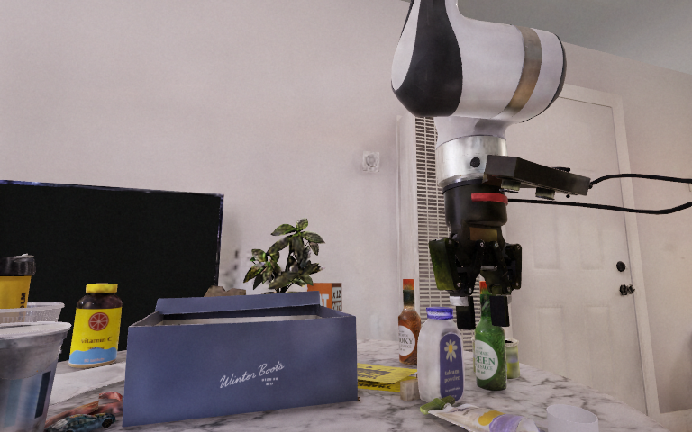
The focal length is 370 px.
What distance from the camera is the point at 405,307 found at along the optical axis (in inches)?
31.41

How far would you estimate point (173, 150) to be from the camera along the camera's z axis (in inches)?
61.51

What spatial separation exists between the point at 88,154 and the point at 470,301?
1.602 meters

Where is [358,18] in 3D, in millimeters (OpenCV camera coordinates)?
(64, -1045, 1943)

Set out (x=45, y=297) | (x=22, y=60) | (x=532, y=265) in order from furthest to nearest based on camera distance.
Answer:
(x=532, y=265)
(x=22, y=60)
(x=45, y=297)

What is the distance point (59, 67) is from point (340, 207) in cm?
128.3

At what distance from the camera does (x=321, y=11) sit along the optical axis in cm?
188.2

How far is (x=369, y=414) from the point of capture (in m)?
0.494

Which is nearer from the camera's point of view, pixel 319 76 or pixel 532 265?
pixel 319 76

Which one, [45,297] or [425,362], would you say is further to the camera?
[45,297]

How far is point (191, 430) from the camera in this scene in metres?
0.438

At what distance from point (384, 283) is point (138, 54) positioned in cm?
149.3

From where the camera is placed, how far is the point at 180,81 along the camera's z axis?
5.298 feet

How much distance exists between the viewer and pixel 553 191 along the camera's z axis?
16.17 inches

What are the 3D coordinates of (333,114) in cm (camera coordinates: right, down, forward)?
(-6.0, -50.1, 181.6)

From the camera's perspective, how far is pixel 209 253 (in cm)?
131.6

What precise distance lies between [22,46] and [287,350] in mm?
1745
